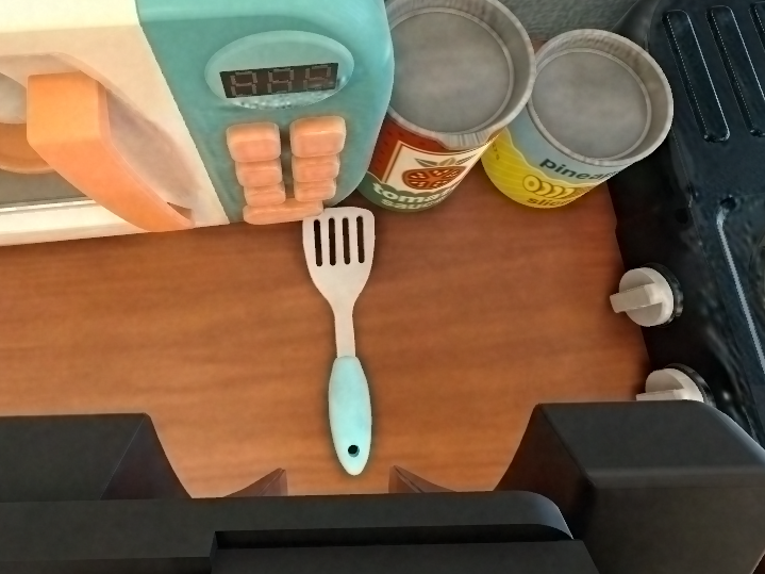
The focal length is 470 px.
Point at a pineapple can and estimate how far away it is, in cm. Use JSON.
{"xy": [611, 82], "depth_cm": 21.5}
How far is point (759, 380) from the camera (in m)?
0.195
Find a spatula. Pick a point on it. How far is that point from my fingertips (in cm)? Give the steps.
Where the fingertips would meet: pixel (338, 478), depth: about 15.3 cm
Spatula: pixel (344, 410), depth: about 21.8 cm
Ahead = object depth - fingertip depth = 21.8 - 15.3 = 6.5 cm
Right of the fingertips: about 0.4 cm
Down from the fingertips: about -0.2 cm
Total distance = sqrt(ahead^2 + right^2 + down^2) = sqrt(6.5^2 + 0.4^2 + (-0.2)^2) = 6.5 cm
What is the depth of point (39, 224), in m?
0.211
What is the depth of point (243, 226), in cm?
24.3
